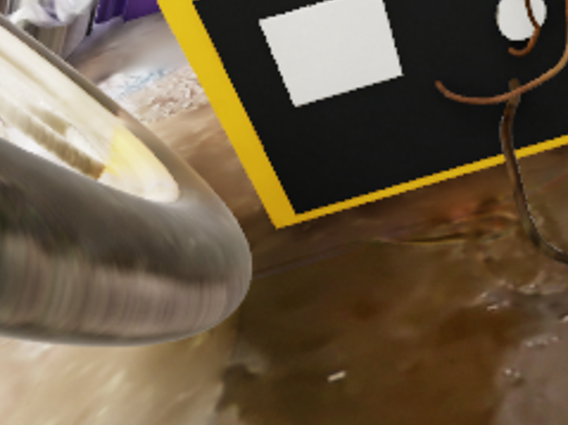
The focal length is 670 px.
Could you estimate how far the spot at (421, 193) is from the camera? 56.5 cm
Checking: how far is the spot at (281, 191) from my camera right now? 55.4 cm
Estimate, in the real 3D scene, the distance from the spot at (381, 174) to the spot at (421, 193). 4.5 cm
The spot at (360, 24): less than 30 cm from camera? no
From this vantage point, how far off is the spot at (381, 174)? 54.4 cm
